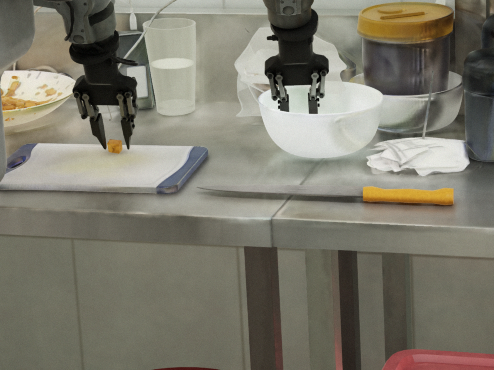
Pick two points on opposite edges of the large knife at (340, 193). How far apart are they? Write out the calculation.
True span: about 32.4 cm
Edge pixels: (223, 191), (453, 196)
Span in pixels = sqrt((453 - 223)^2 + (196 - 191)^2) = 230 px
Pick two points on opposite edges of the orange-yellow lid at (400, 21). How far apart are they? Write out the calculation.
True span: about 14.4 cm
Edge pixels: (357, 21), (453, 21)
Span in pixels = 453 - 357 = 96 px
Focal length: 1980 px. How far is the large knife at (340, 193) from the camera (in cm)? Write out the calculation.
Depth = focal length * true span / span in pixels = 1980 * 32.4 / 230 = 278.9 cm
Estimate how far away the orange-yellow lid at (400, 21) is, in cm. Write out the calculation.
Depth = focal length * true span / span in pixels = 1980 * 14.4 / 96 = 297.0 cm
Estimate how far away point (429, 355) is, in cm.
301.1
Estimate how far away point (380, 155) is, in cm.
283.8
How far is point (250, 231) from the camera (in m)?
2.678
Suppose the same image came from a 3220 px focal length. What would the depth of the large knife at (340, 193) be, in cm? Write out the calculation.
Depth = focal length * true span / span in pixels = 3220 * 32.4 / 230 = 453.6 cm
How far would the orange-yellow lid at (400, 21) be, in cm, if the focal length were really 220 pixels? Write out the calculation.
Depth = focal length * true span / span in pixels = 220 * 14.4 / 96 = 33.0 cm
